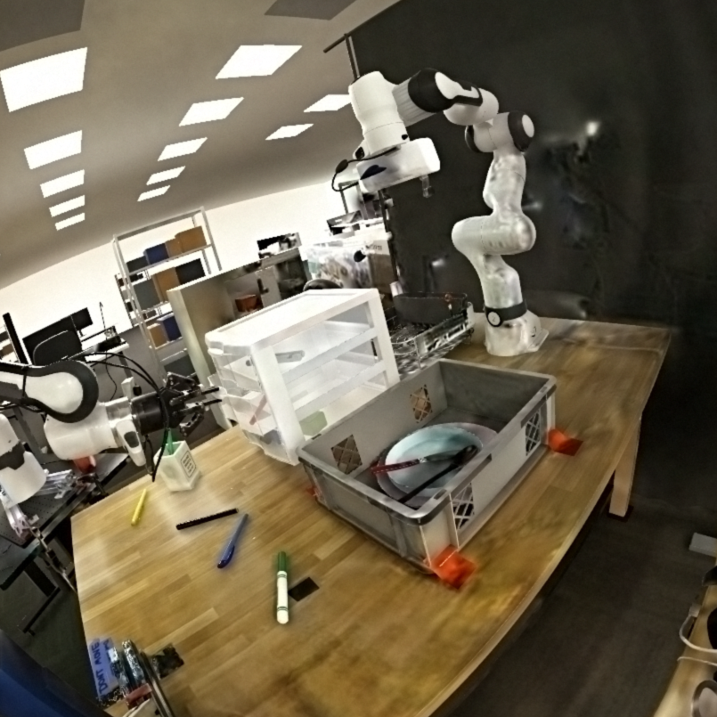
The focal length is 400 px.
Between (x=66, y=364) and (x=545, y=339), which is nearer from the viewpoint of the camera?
(x=66, y=364)

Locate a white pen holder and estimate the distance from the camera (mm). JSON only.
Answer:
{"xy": [187, 473], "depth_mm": 837}

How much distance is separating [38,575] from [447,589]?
2.056 meters

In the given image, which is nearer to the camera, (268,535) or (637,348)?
(268,535)

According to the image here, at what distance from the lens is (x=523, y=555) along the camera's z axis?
0.475 m

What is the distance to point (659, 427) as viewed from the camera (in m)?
1.103

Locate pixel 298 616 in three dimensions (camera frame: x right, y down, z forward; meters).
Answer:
(-0.084, 0.358, 0.472)

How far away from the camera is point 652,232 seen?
35.94 inches

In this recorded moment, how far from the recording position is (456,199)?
1410mm

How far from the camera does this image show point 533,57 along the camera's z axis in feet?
3.009

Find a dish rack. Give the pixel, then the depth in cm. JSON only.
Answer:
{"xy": [426, 341], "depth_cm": 106.8}

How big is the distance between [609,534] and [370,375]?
1142mm

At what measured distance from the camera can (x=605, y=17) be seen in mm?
684

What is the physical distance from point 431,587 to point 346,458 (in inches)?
15.12

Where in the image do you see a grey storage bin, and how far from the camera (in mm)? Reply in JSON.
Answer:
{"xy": [488, 395], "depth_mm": 793}

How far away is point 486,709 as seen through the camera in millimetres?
761

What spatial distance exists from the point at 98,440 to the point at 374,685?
589 millimetres

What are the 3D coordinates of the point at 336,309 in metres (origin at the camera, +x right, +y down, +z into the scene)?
(-0.043, -0.094, 0.764)

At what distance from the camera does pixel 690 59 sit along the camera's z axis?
0.575 meters
